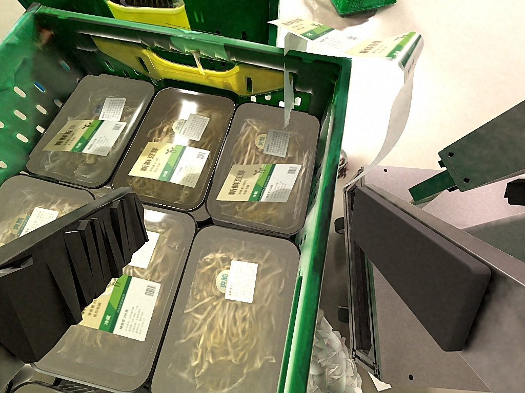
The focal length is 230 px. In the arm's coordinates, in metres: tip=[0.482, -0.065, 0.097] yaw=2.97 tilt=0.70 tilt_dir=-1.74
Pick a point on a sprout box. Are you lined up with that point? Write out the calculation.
Sprout box: at (59, 166)
Spot straight below the gripper: (254, 260)
Error right in the picture ≈ -0.257 m
Error up in the picture ≈ 0.128 m
Picture right, in the arm's axes = (cos(yaw), sin(yaw)) = (cos(2.97), sin(2.97)) = (-0.985, 0.171)
Picture up, in the arm's axes = (-sin(yaw), cos(yaw)) = (-0.171, -0.985)
Move = error right × picture right + error up × picture up = -0.257 × (-0.985, 0.171) + 0.128 × (-0.171, -0.985) = (0.231, -0.170) m
New position = tip + move = (0.482, -0.065) + (0.231, -0.170) = (0.713, -0.235) m
Length of the move = √(0.231² + (-0.170)²) = 0.287 m
Lined up (within 0.02 m)? 0.287 ≥ 0.02, so no
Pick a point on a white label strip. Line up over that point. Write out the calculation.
White label strip: at (403, 104)
Spot straight below the gripper: (254, 260)
Error right in the picture ≈ 0.180 m
Error up in the picture ≈ 0.172 m
Picture right, in the arm's axes = (cos(yaw), sin(yaw)) = (cos(2.97), sin(2.97)) = (-0.985, 0.171)
Picture up, in the arm's axes = (-sin(yaw), cos(yaw)) = (-0.171, -0.985)
Move = error right × picture right + error up × picture up = 0.180 × (-0.985, 0.171) + 0.172 × (-0.171, -0.985) = (-0.207, -0.139) m
New position = tip + move = (0.482, -0.065) + (-0.207, -0.139) = (0.275, -0.204) m
Length of the move = √((-0.207)² + (-0.139)²) = 0.249 m
Lined up before the move (within 0.02 m)? 0.249 ≥ 0.02, so no
